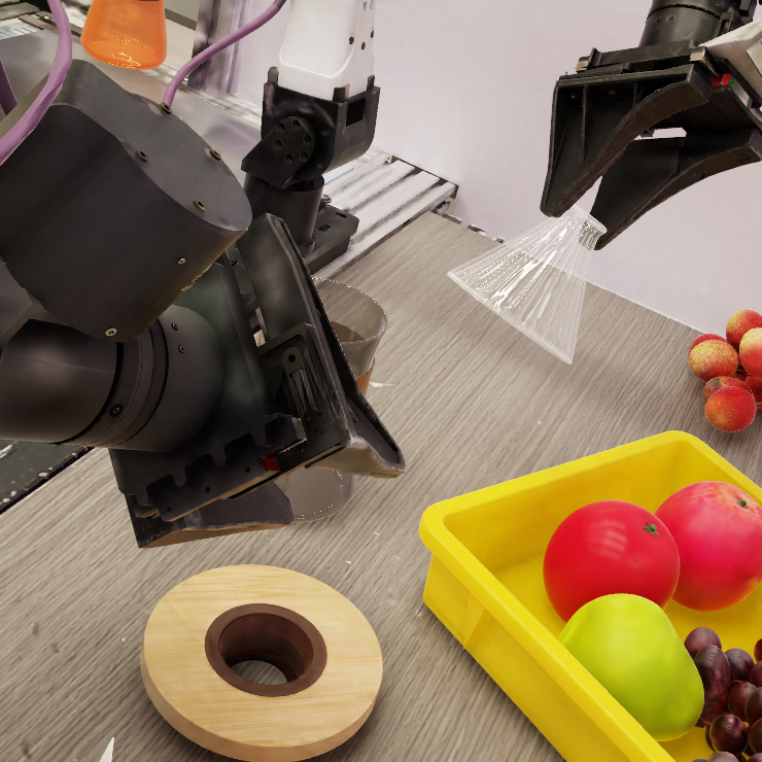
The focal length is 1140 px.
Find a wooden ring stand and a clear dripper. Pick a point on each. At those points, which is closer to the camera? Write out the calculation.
Wooden ring stand: at (351, 663), depth ≈ 58.1 cm
Clear dripper: at (552, 279), depth ≈ 68.5 cm
Compare the depths: 58.1 < 68.5
Closer: wooden ring stand
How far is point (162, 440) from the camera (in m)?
0.421
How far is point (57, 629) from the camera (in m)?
0.582
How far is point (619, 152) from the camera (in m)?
0.677
